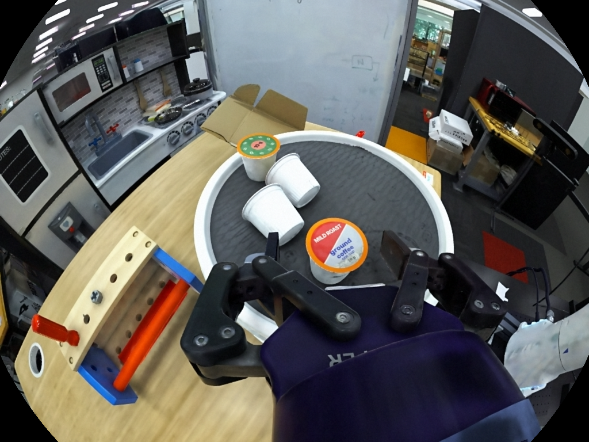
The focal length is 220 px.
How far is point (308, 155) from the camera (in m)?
0.306
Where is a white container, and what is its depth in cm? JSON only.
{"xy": [329, 241], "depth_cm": 17.2}
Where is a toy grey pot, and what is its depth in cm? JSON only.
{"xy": [192, 94], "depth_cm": 73.8}
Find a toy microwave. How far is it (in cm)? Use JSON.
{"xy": [95, 72], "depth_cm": 39.8}
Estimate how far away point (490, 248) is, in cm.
133.9
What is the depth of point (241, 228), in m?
0.229
